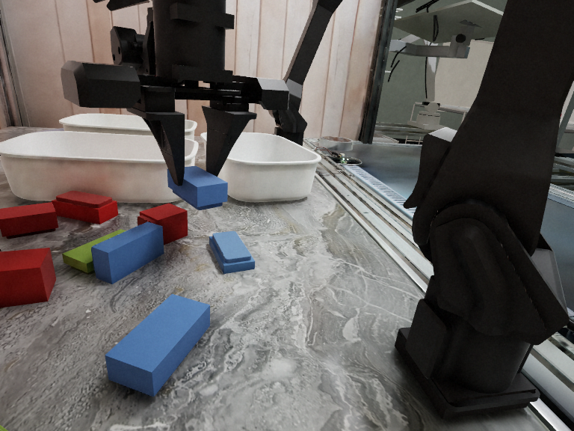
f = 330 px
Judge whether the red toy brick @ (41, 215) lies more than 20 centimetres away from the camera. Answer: Yes.
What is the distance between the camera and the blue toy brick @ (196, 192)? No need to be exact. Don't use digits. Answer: Thirty centimetres.
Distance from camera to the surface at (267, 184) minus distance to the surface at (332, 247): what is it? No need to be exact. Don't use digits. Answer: Nine centimetres.
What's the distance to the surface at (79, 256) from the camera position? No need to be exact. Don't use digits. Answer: Thirty centimetres.
